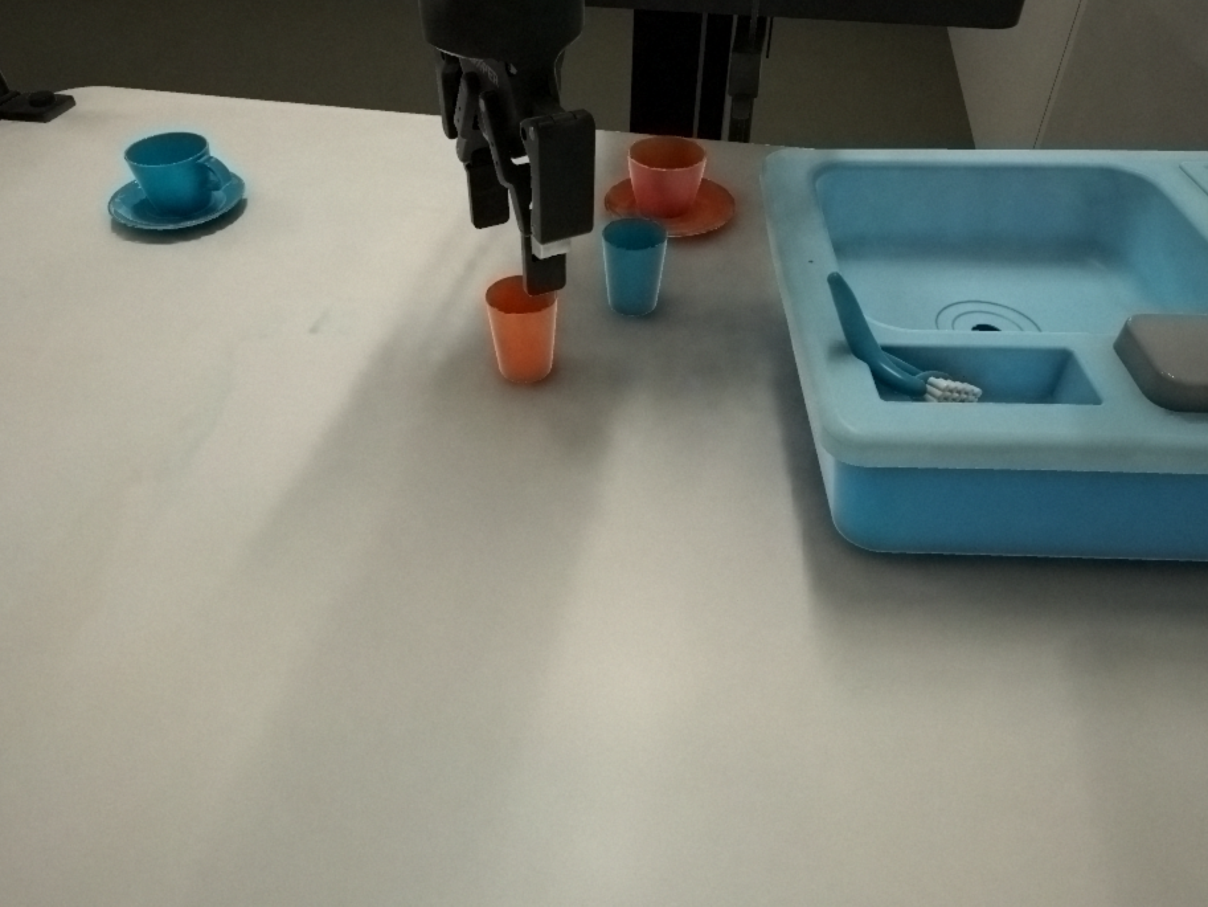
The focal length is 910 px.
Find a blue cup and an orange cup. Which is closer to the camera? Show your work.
Blue cup: at (641, 273), depth: about 56.8 cm
Orange cup: at (521, 333), depth: about 51.2 cm
Compare the depths: 51.2 < 56.8
Answer: orange cup
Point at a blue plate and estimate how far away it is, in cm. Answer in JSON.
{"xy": [131, 211], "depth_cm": 68.9}
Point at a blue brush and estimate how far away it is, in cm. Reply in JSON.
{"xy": [856, 336], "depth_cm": 39.8}
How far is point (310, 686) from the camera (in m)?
0.387
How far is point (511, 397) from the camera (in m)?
0.531
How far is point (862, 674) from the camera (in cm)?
39.1
